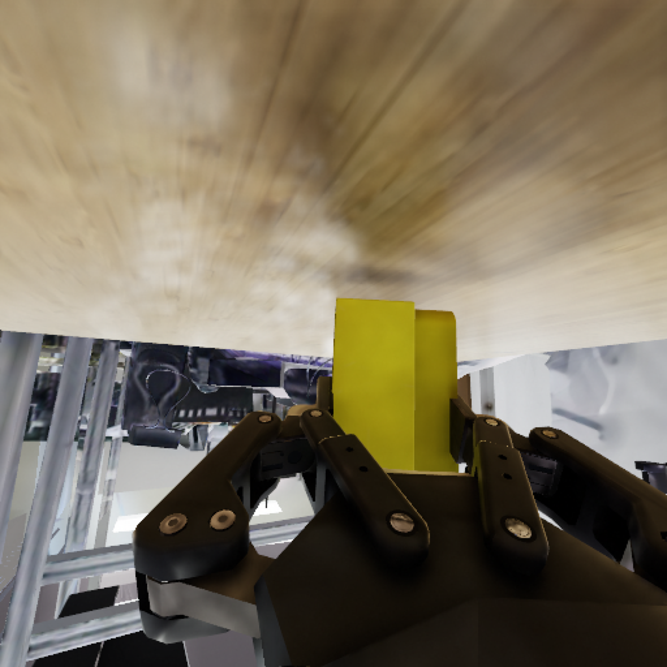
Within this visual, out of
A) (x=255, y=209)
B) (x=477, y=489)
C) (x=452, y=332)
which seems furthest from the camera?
(x=452, y=332)

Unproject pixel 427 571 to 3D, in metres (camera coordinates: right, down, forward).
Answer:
(0.019, 0.048, 0.064)

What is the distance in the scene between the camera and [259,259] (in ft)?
0.50

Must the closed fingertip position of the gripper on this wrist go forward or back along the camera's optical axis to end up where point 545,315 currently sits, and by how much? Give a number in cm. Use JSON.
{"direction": "forward", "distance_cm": 6.9}

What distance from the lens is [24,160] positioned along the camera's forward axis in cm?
9.1

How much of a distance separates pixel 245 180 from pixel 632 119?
0.321ft

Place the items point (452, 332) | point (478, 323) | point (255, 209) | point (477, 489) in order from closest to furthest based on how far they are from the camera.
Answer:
point (477, 489) < point (255, 209) < point (452, 332) < point (478, 323)

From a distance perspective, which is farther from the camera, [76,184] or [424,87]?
[76,184]

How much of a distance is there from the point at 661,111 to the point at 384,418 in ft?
0.41

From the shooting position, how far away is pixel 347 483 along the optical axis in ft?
0.26

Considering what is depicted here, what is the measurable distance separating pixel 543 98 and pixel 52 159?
0.13 metres

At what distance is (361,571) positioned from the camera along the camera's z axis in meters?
0.06

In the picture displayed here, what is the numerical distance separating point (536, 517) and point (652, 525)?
0.03m

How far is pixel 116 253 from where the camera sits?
150 millimetres

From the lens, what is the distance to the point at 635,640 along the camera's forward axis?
3.2 centimetres

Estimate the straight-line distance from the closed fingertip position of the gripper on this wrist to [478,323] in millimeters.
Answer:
145

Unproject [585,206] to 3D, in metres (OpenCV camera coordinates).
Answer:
(0.083, -0.042, 0.105)

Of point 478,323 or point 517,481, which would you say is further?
point 478,323

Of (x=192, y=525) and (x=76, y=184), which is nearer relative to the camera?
(x=192, y=525)

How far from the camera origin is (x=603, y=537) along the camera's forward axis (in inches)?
3.79

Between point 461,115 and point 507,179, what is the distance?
0.03 metres

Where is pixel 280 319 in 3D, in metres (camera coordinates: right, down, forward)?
(-0.046, -0.012, 0.274)

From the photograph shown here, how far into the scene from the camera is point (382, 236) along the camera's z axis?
128mm

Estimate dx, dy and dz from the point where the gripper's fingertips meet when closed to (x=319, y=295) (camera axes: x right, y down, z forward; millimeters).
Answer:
(-35, -58, 34)

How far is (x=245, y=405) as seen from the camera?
1.51 meters

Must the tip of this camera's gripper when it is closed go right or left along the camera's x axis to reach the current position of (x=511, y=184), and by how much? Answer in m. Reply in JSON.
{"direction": "right", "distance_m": 0.027}
